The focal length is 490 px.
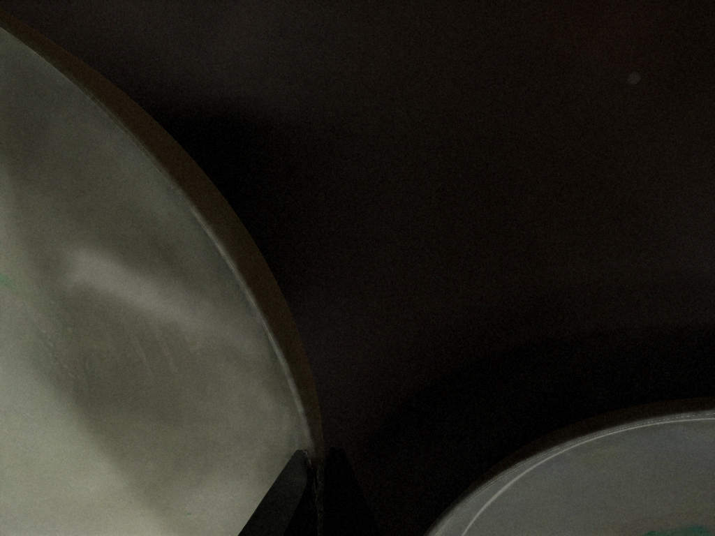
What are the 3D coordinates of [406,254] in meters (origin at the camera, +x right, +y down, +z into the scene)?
(0.013, -0.004, 0.134)

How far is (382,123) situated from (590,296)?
0.068 metres

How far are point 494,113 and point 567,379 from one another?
73 millimetres

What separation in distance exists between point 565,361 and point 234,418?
0.283ft

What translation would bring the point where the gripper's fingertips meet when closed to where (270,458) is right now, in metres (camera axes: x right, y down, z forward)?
(-0.013, 0.005, 0.016)

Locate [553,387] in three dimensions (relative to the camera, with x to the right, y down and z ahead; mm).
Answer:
(54, 33, 135)

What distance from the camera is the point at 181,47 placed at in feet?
0.433

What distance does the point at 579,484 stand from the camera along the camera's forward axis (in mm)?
135

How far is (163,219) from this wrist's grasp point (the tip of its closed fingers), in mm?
58

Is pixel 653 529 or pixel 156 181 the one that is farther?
pixel 653 529

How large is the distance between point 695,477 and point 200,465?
12.6 cm

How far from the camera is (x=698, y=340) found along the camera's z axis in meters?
0.120

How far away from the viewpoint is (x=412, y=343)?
5.63 inches

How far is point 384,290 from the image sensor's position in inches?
5.50

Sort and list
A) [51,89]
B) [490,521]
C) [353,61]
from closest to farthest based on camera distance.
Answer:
[51,89]
[353,61]
[490,521]

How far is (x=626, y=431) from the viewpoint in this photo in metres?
0.128

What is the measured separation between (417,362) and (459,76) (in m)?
0.079

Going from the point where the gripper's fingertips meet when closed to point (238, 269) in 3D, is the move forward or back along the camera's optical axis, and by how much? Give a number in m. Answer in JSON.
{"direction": "back", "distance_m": 0.024}

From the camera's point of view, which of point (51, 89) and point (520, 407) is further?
point (520, 407)

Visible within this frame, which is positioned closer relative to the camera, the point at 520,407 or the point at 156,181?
the point at 156,181

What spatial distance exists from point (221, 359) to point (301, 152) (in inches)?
2.33

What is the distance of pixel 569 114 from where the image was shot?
11.1 centimetres

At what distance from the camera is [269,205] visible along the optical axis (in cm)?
14.1

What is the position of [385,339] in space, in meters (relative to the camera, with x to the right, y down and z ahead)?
(0.008, 0.021, 0.145)

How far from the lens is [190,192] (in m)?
0.071

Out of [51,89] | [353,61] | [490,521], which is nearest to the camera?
[51,89]

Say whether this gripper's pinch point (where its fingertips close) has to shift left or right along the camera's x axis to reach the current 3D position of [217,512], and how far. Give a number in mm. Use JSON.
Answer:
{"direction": "left", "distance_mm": 29}
